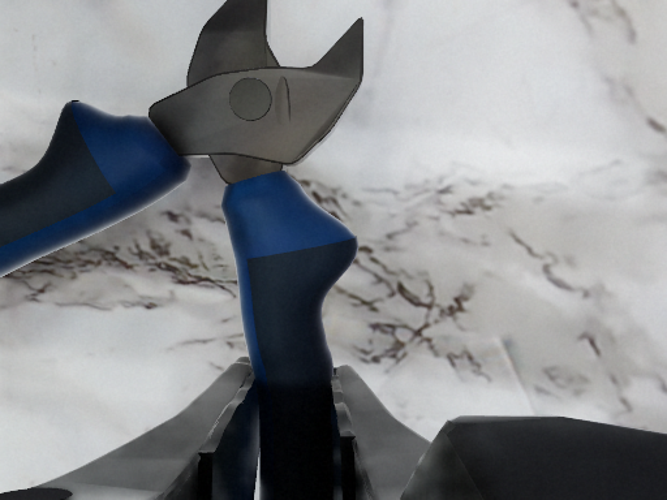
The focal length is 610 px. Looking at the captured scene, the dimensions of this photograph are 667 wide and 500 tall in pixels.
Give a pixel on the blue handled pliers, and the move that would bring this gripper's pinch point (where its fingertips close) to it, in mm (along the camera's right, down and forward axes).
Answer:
(99, 166), offset (-36, -40, -13)

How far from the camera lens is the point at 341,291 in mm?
176

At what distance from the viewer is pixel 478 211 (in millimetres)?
174

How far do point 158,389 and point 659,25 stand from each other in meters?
0.175

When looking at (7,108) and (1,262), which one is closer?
(1,262)

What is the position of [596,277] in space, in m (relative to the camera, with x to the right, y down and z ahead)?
(0.076, 0.008, 0.177)

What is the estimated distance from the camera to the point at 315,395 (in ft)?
0.387

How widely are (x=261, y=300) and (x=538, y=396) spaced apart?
105mm

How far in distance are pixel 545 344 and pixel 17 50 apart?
0.170 metres

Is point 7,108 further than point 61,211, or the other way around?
point 7,108

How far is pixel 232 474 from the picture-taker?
3.70 inches

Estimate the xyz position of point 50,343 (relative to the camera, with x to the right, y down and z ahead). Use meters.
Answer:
(-0.082, 0.027, 0.176)

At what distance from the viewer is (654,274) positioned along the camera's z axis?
177 mm

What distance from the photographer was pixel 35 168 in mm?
116

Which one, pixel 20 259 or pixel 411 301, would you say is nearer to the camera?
pixel 20 259

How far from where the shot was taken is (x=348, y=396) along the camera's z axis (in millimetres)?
107

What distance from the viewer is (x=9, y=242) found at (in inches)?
4.54
